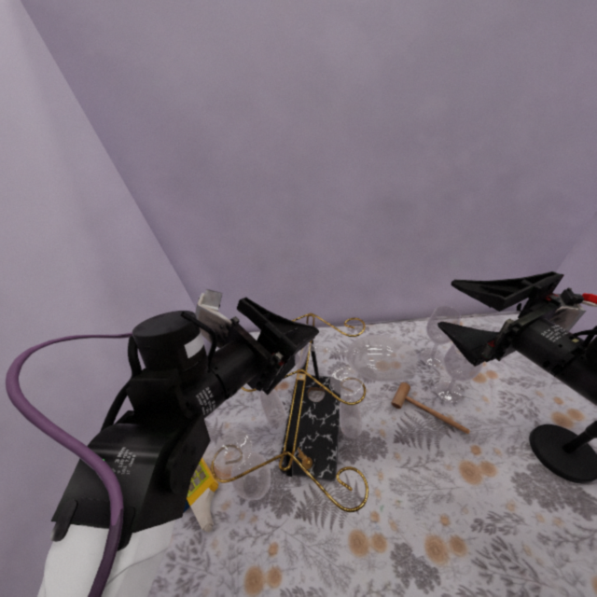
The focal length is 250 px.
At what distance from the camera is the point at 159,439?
0.638ft

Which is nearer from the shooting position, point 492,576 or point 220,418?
point 492,576

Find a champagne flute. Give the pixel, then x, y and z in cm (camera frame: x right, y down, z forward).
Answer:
(270, 409), at (-6.4, 25.6, 57.7)

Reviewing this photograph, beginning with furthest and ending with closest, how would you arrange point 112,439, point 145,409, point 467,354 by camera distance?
point 467,354
point 145,409
point 112,439

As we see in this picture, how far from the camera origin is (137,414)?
234mm

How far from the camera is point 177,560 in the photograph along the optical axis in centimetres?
52.5

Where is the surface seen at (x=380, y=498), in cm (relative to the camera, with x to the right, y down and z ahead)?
(18.1, 44.3, 55.2)

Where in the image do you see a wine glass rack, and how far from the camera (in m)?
[307, 425], 0.671 m

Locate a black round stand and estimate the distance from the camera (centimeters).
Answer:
(564,460), 53.9 centimeters

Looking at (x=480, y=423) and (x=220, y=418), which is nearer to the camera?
(x=480, y=423)

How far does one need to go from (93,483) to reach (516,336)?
0.482 meters

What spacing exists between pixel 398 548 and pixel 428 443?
0.726 ft

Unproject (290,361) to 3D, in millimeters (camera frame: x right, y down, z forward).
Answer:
(-13, 104, 410)

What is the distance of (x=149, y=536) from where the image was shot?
6.79 inches

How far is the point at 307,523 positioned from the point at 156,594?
1.047 feet

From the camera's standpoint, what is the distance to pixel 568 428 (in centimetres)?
59.8

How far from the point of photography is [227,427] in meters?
0.719

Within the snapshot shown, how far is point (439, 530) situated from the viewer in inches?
19.73

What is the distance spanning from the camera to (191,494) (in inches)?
22.89

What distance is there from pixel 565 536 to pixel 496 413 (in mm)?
231
